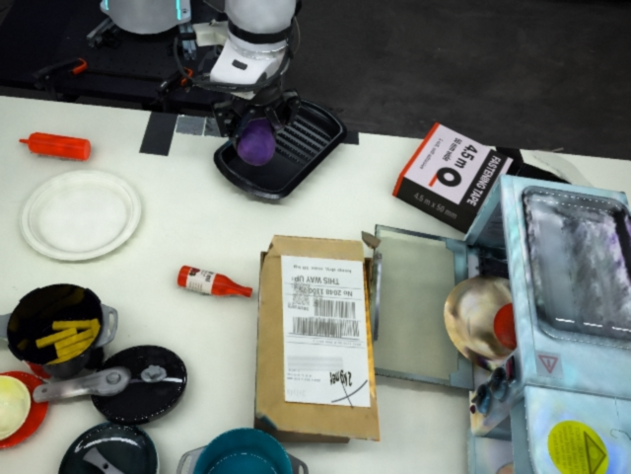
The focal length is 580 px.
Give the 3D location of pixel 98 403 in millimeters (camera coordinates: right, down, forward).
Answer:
(-273, 208, 725)

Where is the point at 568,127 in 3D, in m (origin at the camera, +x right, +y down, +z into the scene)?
(1.042, -0.449, 2.382)

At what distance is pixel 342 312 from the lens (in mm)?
748

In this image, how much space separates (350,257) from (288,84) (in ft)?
5.434

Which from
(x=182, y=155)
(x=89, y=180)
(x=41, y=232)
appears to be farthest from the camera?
(x=182, y=155)

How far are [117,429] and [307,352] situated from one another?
0.253 m

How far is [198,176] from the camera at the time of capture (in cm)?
100.0

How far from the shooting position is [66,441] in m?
0.728

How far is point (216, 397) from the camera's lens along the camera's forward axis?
784 mm

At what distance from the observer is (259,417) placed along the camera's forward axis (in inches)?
26.08

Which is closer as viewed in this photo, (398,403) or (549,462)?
(549,462)

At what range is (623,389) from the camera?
2.092ft

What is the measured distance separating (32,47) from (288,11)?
729mm

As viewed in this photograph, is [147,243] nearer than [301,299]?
No

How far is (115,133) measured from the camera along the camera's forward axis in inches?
40.63

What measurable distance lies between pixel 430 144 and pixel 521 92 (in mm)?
1656

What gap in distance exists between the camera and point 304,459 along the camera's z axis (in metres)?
0.752
